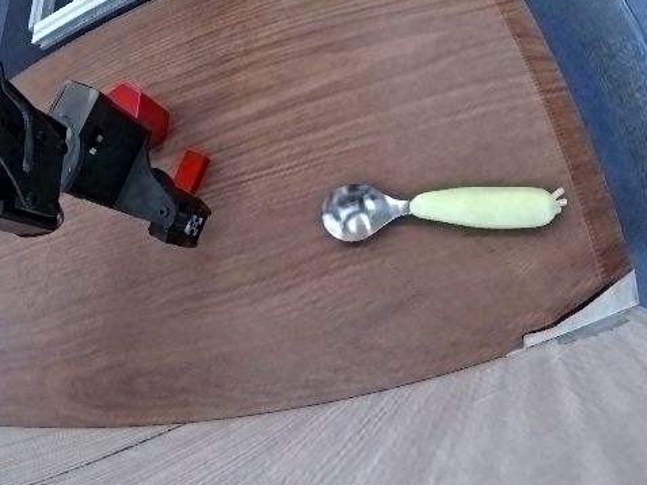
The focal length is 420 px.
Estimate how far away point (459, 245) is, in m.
0.247
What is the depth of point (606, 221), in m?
0.236
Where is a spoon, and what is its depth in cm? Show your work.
Position in the image: (498, 210)
Edges: (321, 212), (557, 212)
Span in the image = 557 − 321 = 236 px
Physical span ≈ 14.3 cm
Distance from the camera = focal length × physical span / span in the image = 420 × 14.3 / 236 = 25.4 cm
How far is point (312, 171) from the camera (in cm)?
26.7
